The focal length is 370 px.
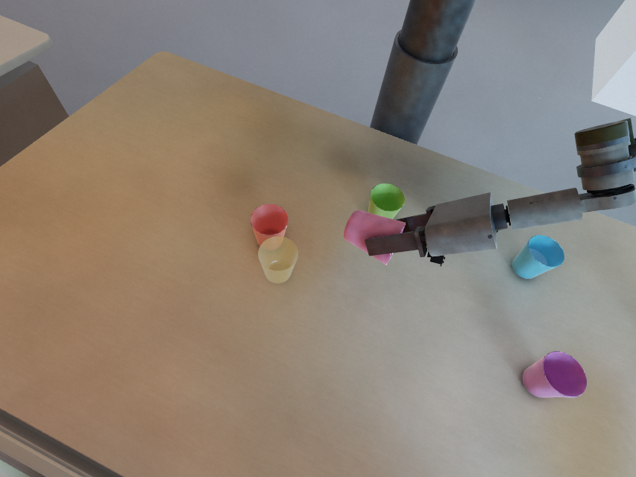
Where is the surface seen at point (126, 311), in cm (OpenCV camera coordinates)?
(-35.9, 13.8, 69.5)

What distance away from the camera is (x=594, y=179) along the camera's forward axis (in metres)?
0.45

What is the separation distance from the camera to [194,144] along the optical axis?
3.032 ft

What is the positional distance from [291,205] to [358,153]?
0.797ft

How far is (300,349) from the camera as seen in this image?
27.15 inches

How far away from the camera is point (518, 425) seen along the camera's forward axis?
659mm

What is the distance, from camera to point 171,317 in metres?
0.70

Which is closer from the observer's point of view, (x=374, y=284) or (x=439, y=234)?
(x=439, y=234)

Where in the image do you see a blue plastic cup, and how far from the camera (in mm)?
(534, 262), 750 mm

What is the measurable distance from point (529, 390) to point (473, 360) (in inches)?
4.16

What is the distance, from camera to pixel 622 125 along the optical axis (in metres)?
0.42

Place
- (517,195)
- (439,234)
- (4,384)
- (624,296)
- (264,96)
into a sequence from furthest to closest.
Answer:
(264,96) > (517,195) > (624,296) > (4,384) > (439,234)

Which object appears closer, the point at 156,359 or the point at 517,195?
the point at 156,359

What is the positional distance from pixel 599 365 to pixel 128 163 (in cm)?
109.8

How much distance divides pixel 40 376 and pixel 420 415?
2.143ft

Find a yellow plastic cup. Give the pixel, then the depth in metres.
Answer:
(282, 261), 0.774 metres

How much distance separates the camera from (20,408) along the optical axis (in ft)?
1.96

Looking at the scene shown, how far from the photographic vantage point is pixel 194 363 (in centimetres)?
66.0

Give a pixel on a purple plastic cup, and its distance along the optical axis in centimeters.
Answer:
[563, 367], 66.8 centimeters

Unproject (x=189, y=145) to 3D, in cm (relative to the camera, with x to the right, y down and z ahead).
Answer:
(-31.9, -23.1, 92.1)

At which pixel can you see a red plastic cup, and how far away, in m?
(271, 222), 0.793 m
